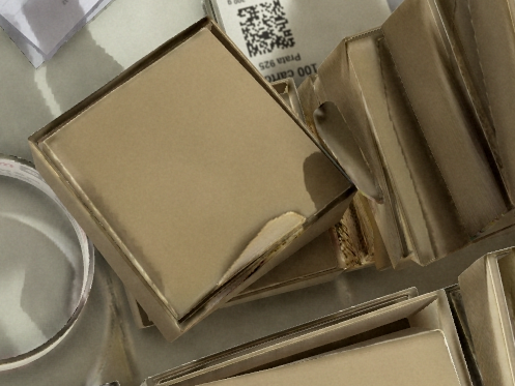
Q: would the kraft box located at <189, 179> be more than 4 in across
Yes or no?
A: no
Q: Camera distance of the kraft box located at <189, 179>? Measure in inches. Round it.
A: 16 in
